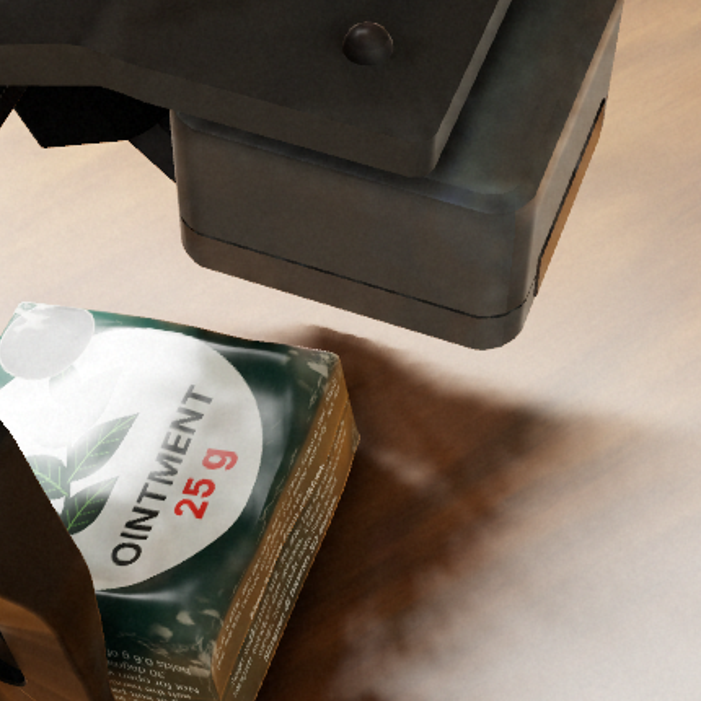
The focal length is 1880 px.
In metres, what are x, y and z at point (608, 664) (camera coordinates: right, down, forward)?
(0.039, 0.048, 0.287)

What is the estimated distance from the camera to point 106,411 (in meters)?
0.30

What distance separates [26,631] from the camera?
0.25m

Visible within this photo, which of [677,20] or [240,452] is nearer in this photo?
[240,452]

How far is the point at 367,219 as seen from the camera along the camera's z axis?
7.73 inches

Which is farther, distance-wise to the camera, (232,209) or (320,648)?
(320,648)

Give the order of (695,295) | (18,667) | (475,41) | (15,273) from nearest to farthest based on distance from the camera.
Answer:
1. (475,41)
2. (18,667)
3. (695,295)
4. (15,273)

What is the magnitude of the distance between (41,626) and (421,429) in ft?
0.32

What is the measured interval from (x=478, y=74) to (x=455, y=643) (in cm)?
12.0

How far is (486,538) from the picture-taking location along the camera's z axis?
0.31 m

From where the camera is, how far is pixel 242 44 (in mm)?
193

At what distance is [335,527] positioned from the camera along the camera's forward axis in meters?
0.31

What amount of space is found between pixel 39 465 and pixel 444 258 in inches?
4.78

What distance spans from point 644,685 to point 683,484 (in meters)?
0.04

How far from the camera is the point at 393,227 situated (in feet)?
0.64

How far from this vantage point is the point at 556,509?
1.008ft

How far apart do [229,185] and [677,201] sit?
6.54 inches

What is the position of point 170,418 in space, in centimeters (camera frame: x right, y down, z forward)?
(-2.9, 1.1, 30.0)

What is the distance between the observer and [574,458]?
12.34 inches

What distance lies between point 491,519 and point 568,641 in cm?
2.7

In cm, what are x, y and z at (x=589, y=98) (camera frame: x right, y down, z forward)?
(2.6, -2.7, 20.6)

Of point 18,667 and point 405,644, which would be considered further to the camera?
point 405,644

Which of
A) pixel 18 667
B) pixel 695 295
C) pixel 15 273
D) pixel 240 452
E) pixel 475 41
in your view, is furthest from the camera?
pixel 15 273
